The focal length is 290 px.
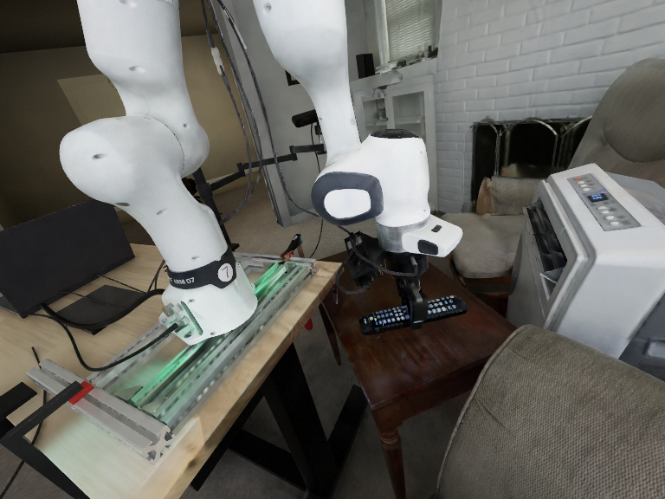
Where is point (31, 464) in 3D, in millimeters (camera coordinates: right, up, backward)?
(-475, -339, -451)

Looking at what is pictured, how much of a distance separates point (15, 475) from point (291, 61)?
2.335 ft

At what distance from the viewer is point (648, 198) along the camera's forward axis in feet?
2.027

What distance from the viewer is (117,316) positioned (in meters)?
0.690

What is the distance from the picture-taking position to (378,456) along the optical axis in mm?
1006

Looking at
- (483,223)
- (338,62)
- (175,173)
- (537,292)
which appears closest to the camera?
(338,62)

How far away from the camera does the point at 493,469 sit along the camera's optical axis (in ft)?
1.426

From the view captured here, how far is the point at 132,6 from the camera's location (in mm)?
332

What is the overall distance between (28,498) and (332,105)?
1.796 meters

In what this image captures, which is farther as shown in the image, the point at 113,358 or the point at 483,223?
the point at 483,223

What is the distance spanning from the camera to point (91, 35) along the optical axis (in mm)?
343

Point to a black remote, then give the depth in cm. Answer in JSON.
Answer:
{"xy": [372, 324], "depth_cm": 54.9}

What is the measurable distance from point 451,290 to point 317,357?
0.860 meters

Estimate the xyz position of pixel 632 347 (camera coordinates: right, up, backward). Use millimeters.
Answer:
(557, -182, -531)

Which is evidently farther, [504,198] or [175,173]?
[504,198]

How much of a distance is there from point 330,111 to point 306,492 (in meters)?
1.019

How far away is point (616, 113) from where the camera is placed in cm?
112.4

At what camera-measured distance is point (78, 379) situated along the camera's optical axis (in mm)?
540
